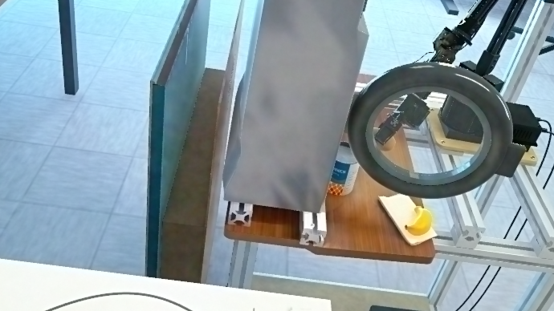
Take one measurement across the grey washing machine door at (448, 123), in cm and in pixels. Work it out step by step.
True size: about 24.5 cm
Endpoints: (353, 156), (506, 104)
Size in the image = sqrt((506 - 353)^2 + (156 - 104)^2) = 162 px
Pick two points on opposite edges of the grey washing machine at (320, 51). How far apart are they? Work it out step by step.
True size: about 16.6 cm
Endpoints: (249, 38), (362, 59)
Size in the image = sqrt((362 - 249)^2 + (59 - 38)^2) = 115 px
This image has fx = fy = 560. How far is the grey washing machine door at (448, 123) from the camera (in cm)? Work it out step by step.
Depth = focal length * true size / size in the image = 560 * 24.5 / 162 = 84.7 cm
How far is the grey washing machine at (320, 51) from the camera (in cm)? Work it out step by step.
Depth = focal length * true size / size in the image = 560 * 16.6 / 115 = 80.8 cm
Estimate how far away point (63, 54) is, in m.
2.324
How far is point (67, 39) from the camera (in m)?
2.284
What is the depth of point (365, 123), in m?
0.882
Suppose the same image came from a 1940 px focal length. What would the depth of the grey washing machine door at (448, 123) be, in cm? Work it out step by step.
Depth = focal length * true size / size in the image = 1940 * 24.5 / 162 = 293.4 cm
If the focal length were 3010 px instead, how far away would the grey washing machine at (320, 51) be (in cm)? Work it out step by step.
Depth = focal length * true size / size in the image = 3010 * 16.6 / 115 = 434.5 cm
